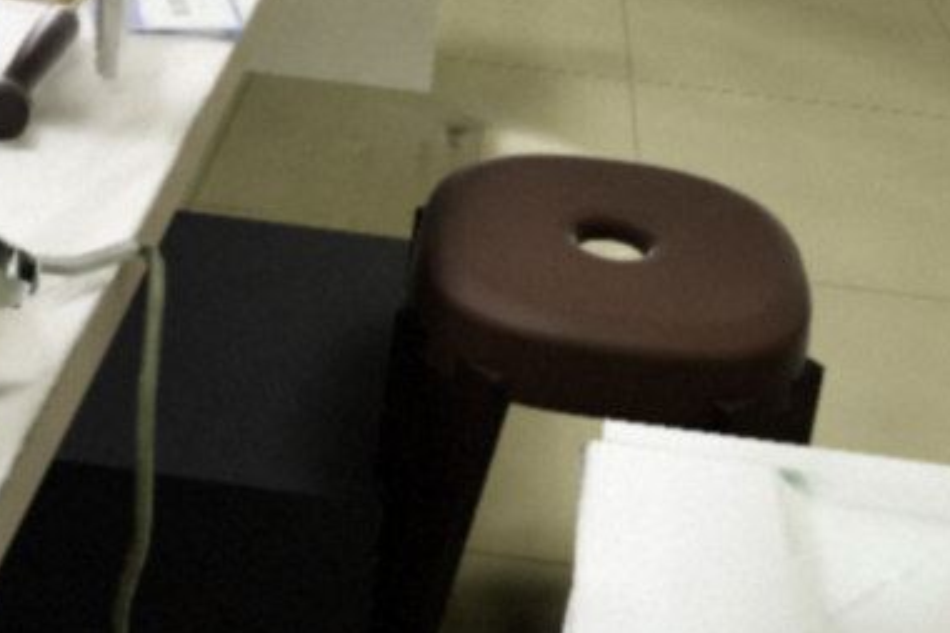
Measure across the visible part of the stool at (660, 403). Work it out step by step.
Physical size ≈ 29.3 cm
Edges: (385, 395), (817, 408)
Apparent size = √((817 − 385)² + (408 − 395)²) = 432 px
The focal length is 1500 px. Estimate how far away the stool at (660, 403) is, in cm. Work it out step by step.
Distance from the camera = focal length × physical size / apparent size = 1500 × 29.3 / 432 = 101.7 cm
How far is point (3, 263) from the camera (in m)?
0.331
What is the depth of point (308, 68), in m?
2.360
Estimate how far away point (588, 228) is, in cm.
109.7
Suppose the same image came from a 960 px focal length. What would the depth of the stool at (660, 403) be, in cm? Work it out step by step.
Distance from the camera = focal length × physical size / apparent size = 960 × 29.3 / 432 = 65.1 cm
